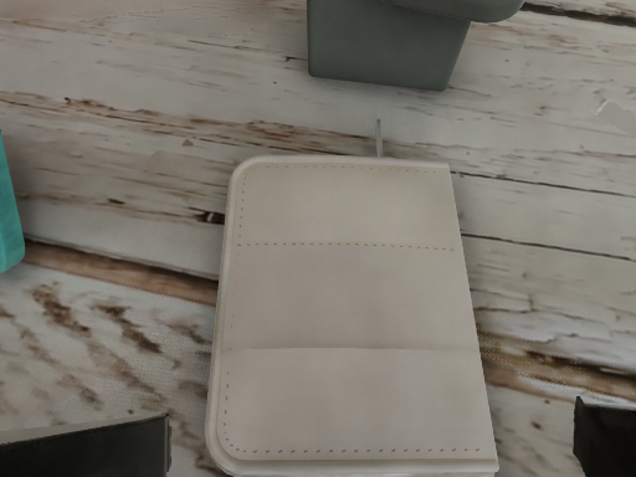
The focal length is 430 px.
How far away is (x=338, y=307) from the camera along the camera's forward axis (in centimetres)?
14.2

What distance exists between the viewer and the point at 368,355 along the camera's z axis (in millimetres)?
136

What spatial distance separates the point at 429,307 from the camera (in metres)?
0.146

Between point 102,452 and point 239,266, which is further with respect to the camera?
point 239,266

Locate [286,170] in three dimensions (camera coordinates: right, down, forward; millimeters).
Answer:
(-12, -26, 166)

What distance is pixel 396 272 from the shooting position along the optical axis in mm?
150

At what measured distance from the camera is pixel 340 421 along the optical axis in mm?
128

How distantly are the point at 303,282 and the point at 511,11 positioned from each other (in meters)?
0.125

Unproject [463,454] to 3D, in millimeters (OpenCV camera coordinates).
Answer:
(43, 64, 128)

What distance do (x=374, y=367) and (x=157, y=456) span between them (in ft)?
0.225

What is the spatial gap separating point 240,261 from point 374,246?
0.156 feet

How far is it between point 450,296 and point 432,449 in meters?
0.049

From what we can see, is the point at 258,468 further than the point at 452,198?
No

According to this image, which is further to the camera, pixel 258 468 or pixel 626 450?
pixel 258 468

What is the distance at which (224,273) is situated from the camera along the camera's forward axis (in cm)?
14.7

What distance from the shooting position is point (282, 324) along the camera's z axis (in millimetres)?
139

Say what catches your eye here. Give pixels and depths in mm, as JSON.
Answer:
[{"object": "beige zip wallet", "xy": [358, 236], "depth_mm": 154}]

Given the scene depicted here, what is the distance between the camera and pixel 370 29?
0.188m
